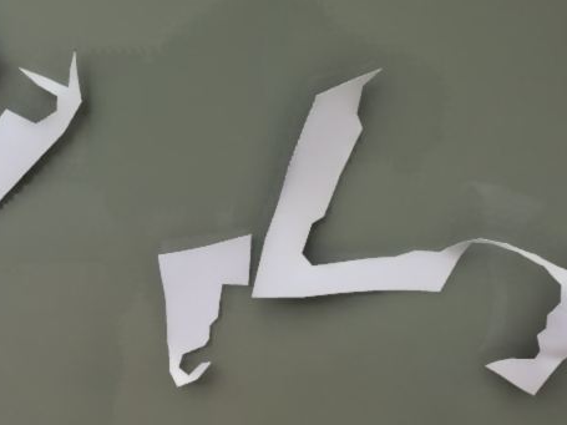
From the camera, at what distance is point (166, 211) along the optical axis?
139 mm

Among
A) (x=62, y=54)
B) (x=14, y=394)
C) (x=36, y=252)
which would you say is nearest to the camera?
(x=62, y=54)

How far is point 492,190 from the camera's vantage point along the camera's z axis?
0.15m

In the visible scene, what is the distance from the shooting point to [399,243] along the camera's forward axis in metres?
0.15

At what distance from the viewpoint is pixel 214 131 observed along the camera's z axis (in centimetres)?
13.1

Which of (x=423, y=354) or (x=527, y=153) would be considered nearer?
(x=527, y=153)

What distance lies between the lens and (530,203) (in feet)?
0.49

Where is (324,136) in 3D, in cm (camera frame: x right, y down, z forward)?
(0.8, -1.6, 13.1)

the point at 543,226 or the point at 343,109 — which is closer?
the point at 343,109

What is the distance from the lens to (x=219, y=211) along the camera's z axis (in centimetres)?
14.1

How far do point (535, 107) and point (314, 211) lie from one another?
0.05 m

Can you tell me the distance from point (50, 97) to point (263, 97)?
0.04 meters

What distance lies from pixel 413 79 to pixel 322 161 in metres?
0.03

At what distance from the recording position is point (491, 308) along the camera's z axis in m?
0.16

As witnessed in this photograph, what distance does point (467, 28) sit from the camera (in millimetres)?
128

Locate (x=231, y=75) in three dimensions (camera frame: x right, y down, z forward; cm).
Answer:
(-1.1, -2.8, 12.6)
